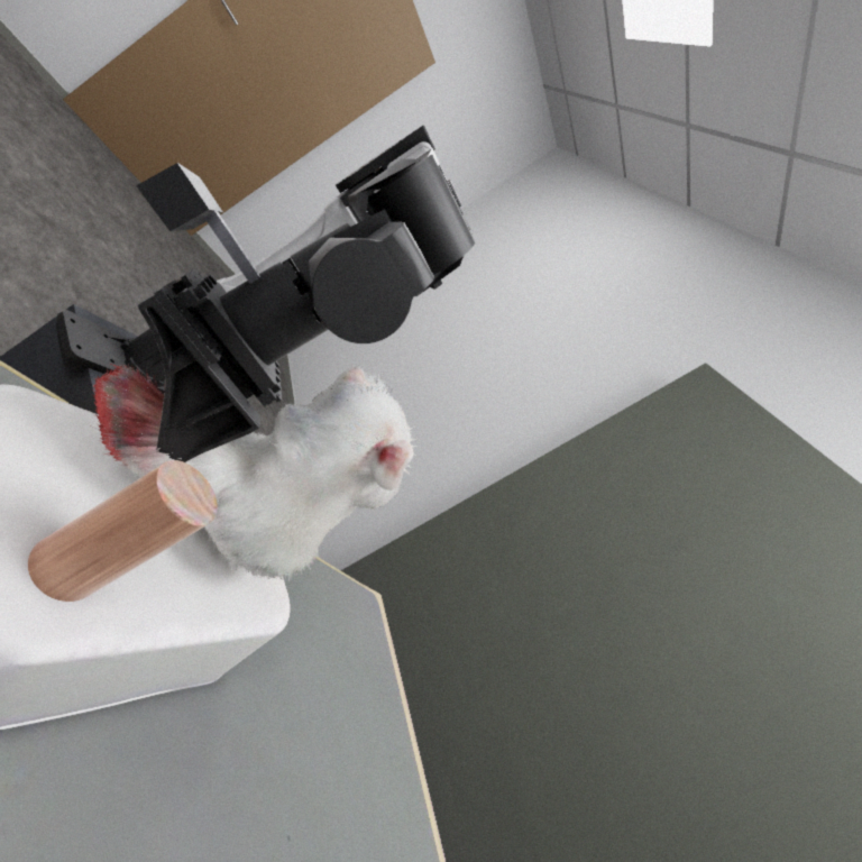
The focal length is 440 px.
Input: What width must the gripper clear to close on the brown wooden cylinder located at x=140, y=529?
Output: I'd estimate 42 mm.
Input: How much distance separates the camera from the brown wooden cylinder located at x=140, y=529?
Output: Approximately 246 mm.
